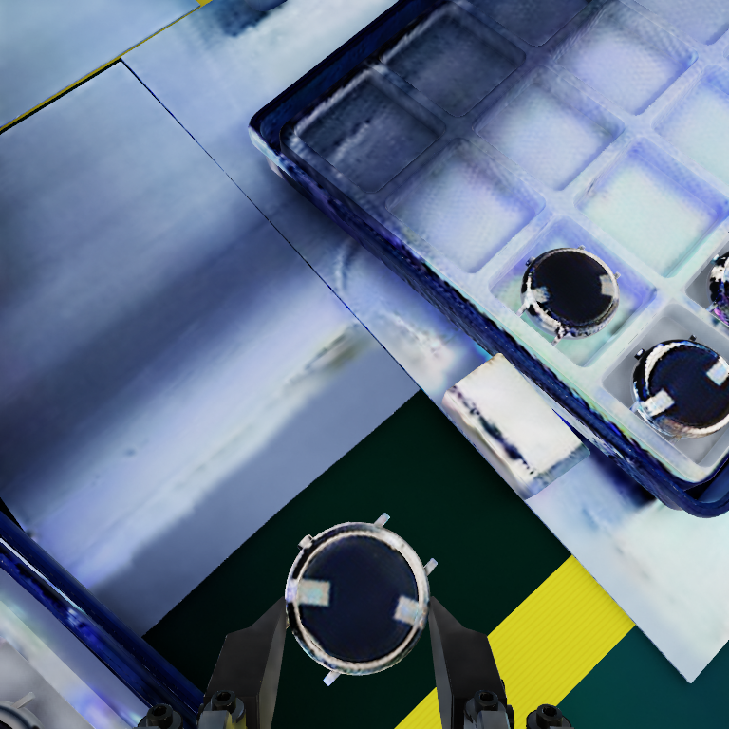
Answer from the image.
how far away is pixel 216,227 from the camera in this shot
1. 16.6 centimeters
2. 69.7 centimeters
3. 34.0 centimeters
4. 142.6 centimeters

3

I want the depth gap: how far behind the blue tray at 98,636 is the white block at 497,401?
1. 9.8 centimeters
2. 16.3 centimeters
3. 26.9 centimeters
4. 5.9 centimeters

4

Please estimate how far the white block at 497,401 lies from the blue tray at 98,636.
1. 5.0 centimeters
2. 7.7 centimeters
3. 18.0 centimeters
4. 11.8 centimeters

3

i need the depth for the sheet at 189,330
1. 32.2 centimeters
2. 81.4 centimeters
3. 51.2 centimeters

1

Need to know if pixel 666,626 is further from the camera than pixel 218,172.
1. Yes
2. No

2

Give me the depth of pixel 328,111.
1. 69.4 centimeters
2. 17.3 centimeters
3. 34.7 centimeters
4. 138.8 centimeters

3

How far is pixel 704,236 from me, looking through this camera?
1. 32.0 centimeters
2. 11.1 centimeters
3. 18.8 centimeters

1

